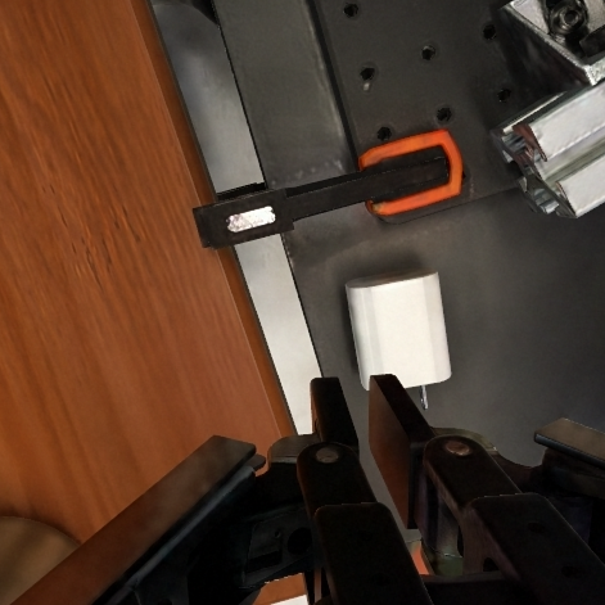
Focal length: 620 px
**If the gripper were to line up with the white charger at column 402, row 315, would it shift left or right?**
Right, that's it.

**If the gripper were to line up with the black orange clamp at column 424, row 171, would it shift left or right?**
Right, that's it.

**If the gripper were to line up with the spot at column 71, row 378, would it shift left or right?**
Left, that's it.

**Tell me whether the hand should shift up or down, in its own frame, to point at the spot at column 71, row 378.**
Move the gripper down.

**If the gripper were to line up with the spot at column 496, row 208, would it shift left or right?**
Right, that's it.

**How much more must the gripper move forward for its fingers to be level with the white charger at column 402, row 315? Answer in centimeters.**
About 9.6 cm, forward only.

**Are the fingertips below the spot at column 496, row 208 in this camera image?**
Yes.

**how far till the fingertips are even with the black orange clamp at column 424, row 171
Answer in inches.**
I'd say 3.7 in.

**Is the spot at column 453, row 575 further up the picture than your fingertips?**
No.

